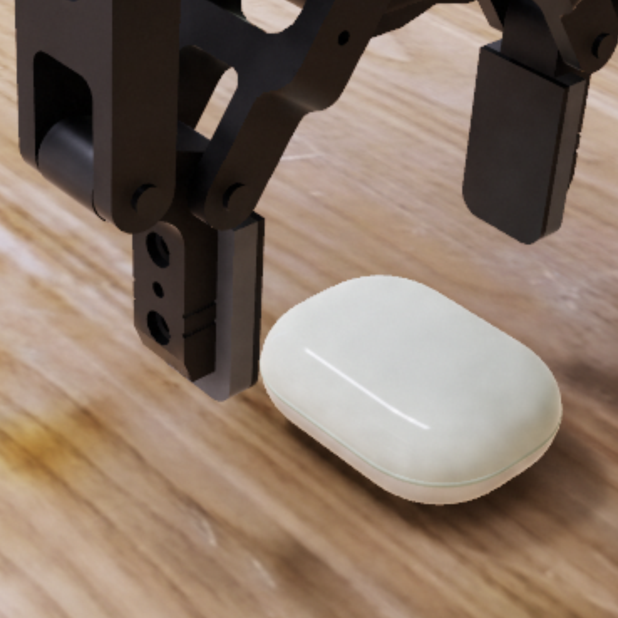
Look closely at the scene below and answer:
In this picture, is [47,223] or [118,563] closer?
[118,563]

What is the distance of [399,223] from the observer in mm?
399

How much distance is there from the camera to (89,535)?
12.14 inches

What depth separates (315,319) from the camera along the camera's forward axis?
0.33 m

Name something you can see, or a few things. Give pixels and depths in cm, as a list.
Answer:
- small white case [382, 364]: 31.6 cm

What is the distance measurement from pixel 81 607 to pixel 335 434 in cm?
5.8

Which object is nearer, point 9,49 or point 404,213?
point 404,213

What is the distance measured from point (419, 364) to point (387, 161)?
0.387ft

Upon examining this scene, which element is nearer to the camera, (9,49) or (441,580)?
(441,580)

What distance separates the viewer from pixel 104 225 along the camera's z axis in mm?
396

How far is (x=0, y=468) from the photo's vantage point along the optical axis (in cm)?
32.3

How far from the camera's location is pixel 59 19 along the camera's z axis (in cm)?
23.4

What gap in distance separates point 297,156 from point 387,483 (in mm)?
138

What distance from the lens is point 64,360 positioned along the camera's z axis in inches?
13.86

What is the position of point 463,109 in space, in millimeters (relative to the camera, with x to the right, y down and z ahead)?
(42, -55, 448)

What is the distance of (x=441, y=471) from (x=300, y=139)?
0.15 meters

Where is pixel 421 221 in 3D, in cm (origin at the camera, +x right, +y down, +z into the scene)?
(2.8, -2.1, 40.0)

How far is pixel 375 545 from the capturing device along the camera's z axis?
308 millimetres
